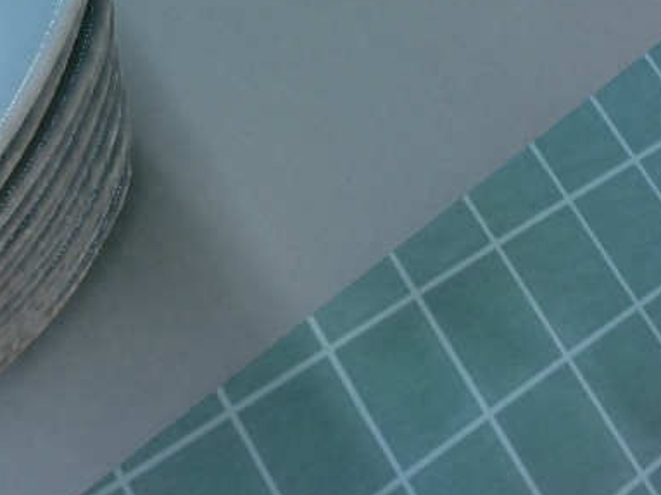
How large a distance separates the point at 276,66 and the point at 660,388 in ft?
0.625

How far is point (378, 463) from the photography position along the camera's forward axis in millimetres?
207

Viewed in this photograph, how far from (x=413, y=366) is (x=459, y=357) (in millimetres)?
18

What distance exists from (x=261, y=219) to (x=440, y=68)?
0.102m

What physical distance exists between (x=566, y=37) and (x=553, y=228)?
0.296ft

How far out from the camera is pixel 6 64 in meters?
0.073

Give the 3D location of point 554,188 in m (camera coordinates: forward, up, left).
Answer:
(0.255, 0.024, -0.088)

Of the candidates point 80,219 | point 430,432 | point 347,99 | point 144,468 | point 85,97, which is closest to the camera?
point 85,97

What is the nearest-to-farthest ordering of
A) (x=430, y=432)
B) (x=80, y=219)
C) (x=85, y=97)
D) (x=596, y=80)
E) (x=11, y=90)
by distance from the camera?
(x=11, y=90)
(x=85, y=97)
(x=80, y=219)
(x=430, y=432)
(x=596, y=80)

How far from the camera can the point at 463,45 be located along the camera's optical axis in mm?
259

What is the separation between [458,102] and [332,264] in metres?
0.089

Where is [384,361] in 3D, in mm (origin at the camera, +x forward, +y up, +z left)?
(216, -40, -18)

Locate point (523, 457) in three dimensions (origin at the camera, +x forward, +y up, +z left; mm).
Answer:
(224, -74, -66)

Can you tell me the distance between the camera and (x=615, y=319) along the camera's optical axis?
0.818 feet

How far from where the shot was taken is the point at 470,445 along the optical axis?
21.9 cm

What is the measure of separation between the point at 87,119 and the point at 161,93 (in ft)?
0.390

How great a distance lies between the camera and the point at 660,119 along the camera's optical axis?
280mm

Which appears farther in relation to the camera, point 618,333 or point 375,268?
point 618,333

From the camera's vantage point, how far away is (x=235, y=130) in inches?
8.59

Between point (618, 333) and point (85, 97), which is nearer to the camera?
point (85, 97)

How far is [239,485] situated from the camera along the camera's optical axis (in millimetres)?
191

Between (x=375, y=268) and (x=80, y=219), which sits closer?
(x=80, y=219)

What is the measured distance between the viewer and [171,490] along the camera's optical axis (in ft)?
0.605
